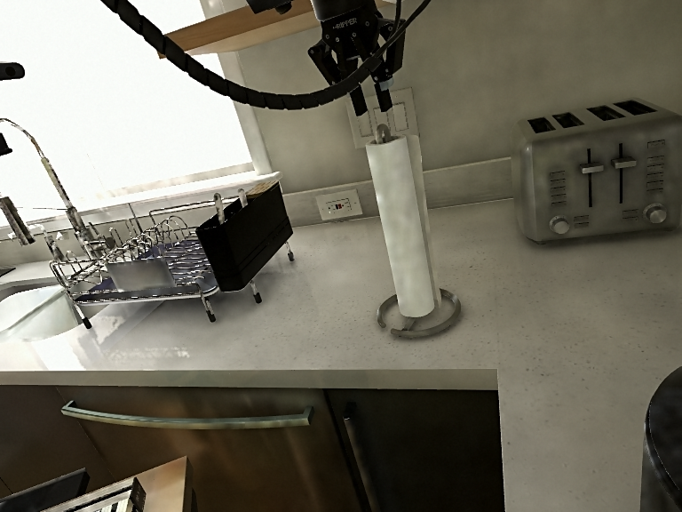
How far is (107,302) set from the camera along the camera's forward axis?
3.140 feet

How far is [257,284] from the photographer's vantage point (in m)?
0.99

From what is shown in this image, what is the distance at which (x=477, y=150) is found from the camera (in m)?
1.07

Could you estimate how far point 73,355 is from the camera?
2.951ft

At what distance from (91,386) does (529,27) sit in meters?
1.17

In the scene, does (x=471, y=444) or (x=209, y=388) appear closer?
(x=471, y=444)

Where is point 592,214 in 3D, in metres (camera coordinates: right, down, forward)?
(0.449, -0.074, 0.774)

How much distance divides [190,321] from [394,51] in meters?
0.67

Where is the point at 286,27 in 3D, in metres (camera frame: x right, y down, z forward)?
(-0.110, -0.459, 0.871)

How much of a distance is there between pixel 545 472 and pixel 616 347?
21.8cm

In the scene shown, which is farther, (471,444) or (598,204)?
(598,204)

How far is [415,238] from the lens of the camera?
0.65 meters

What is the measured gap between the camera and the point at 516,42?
37.40 inches

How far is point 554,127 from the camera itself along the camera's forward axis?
81.1cm

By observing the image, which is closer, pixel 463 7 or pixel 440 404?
pixel 440 404

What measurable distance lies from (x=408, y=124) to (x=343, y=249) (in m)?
0.35

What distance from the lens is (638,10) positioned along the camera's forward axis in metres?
0.87
